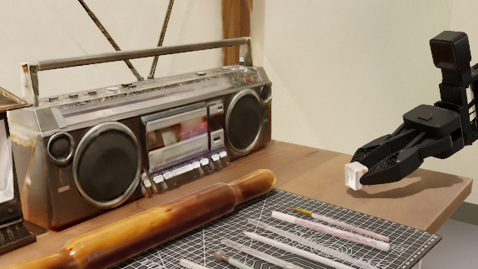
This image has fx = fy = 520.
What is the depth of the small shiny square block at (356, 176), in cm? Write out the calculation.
True span: about 4.1 cm
Opposite edges: (356, 161), (356, 189)
Span in pixels = 189 - 161 = 28 px
Distance from the camera = focal length * true span / span in pixels = 520 * 4.1 / 28 = 76.1 cm
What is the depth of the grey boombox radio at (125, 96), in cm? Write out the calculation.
True span: about 26.2 cm
Opposite edges: (91, 10), (163, 189)
Span in pixels = sqrt((163 - 91)^2 + (189 - 10)^2) = 193 px
Distance from the camera = focal length * true span / span in pixels = 520 * 26.2 / 193 = 70.6 cm
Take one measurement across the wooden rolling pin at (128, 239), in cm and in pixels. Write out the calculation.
True span: about 4.0 cm
Opposite edges: (120, 220), (135, 254)
Span in pixels = sqrt((135 - 120)^2 + (254 - 220)^2) = 37 px
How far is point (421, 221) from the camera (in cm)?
66.1
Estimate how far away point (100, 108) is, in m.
0.652
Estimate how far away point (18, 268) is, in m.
0.465
